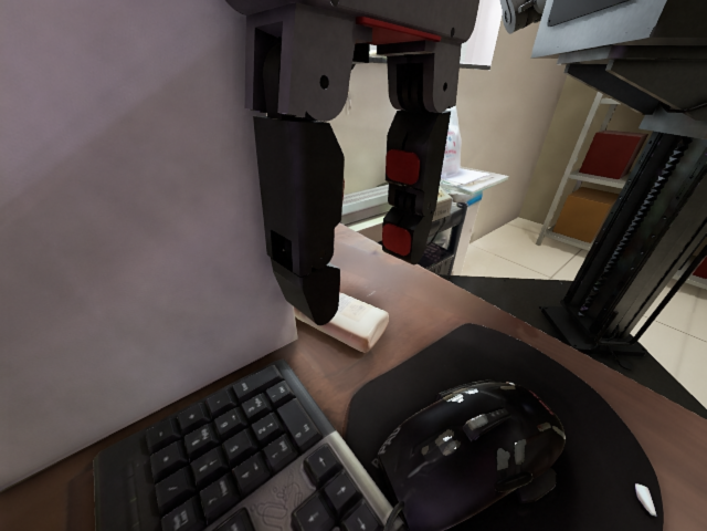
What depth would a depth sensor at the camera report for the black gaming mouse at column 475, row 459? About 16.4 centimetres
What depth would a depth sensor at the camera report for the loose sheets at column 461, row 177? About 117.8 centimetres
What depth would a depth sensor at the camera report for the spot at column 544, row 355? About 26.9 centimetres
